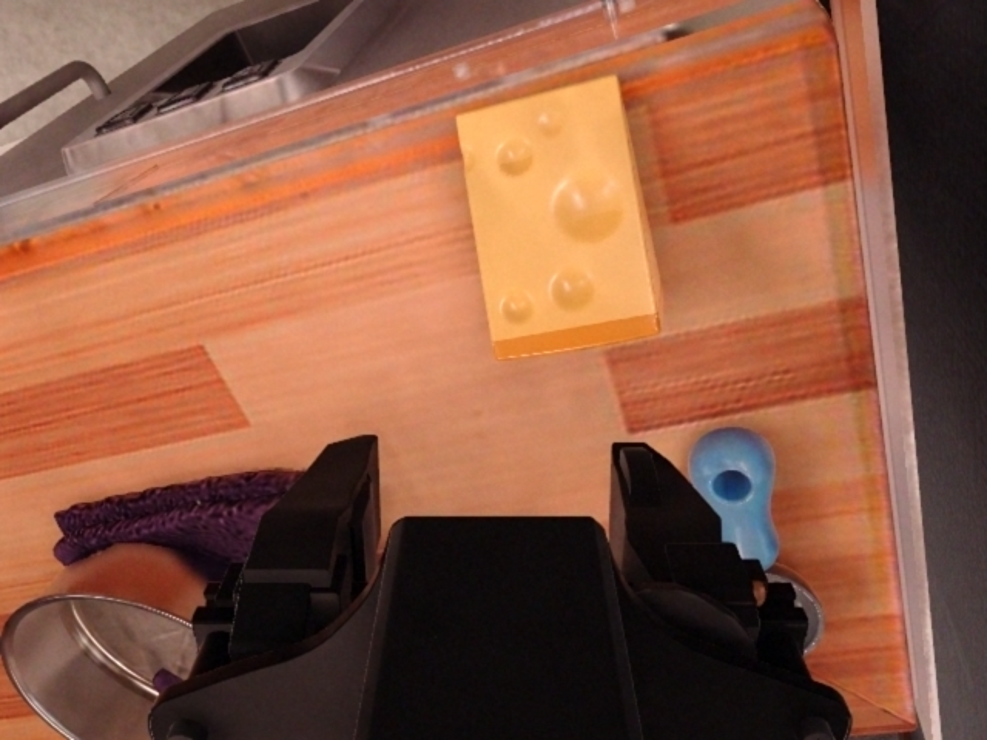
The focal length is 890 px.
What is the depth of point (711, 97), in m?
0.200
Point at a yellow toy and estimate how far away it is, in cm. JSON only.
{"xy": [572, 164], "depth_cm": 19.9}
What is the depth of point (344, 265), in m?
0.236
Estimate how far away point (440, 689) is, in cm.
8.9
